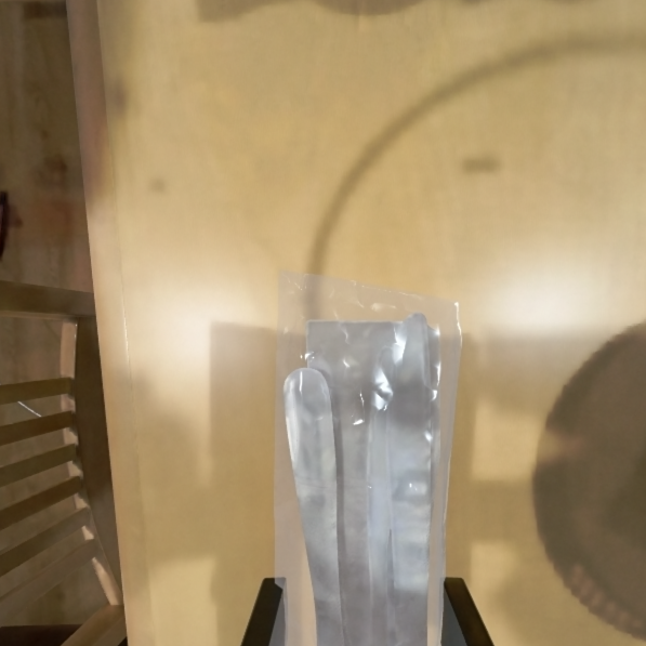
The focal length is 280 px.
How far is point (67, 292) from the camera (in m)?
0.35
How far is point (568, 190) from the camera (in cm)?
15.6
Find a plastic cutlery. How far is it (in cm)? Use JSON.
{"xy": [381, 606], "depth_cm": 7.9}
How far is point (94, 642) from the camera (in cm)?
34.6
